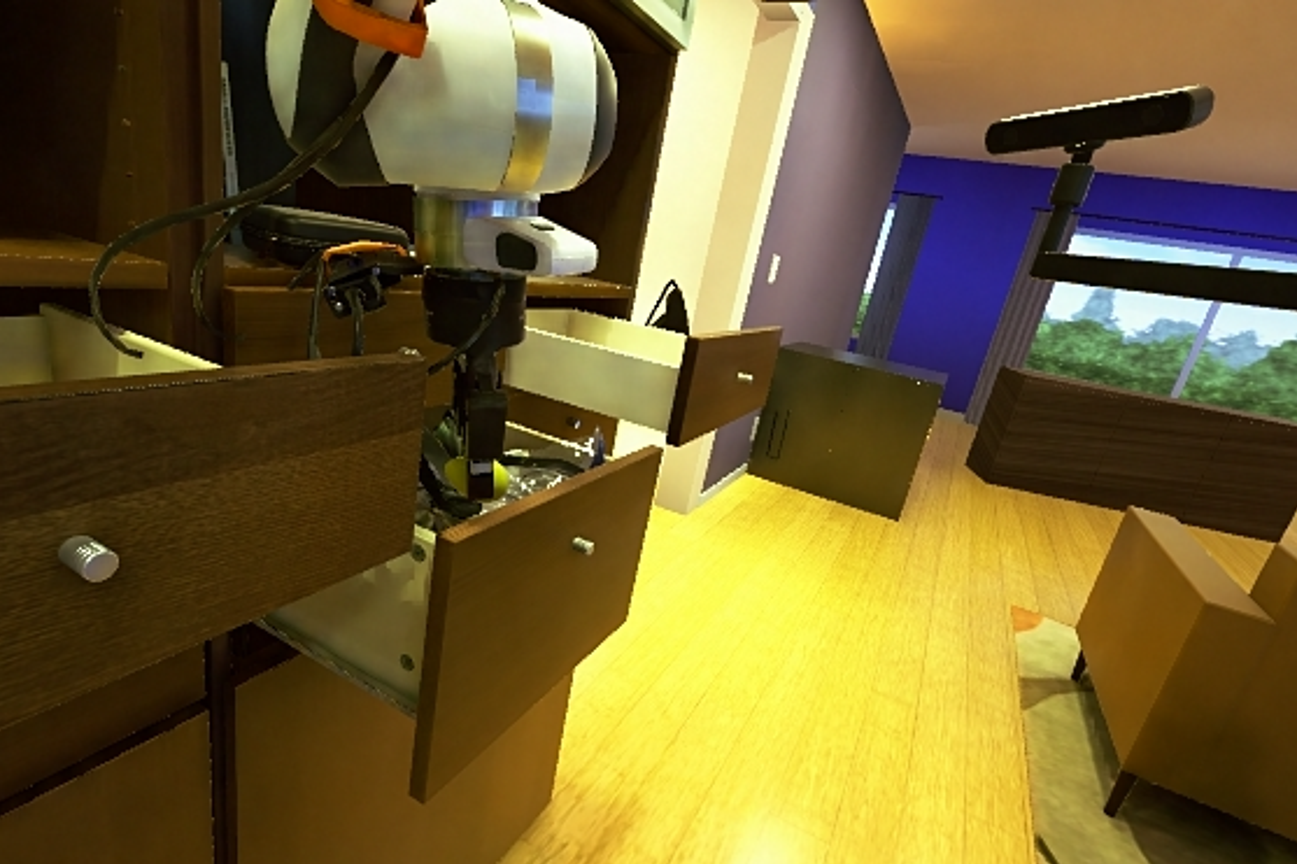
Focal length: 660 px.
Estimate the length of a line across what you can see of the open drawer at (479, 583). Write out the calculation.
Actual size ~ 30.9 cm
Endpoints: (364, 688), (624, 454)
Size in pixels = sqrt((624 - 364)**2 + (688 - 454)**2) = 350 px
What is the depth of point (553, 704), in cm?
126.1
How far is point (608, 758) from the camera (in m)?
1.585
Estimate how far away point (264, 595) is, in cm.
32.0
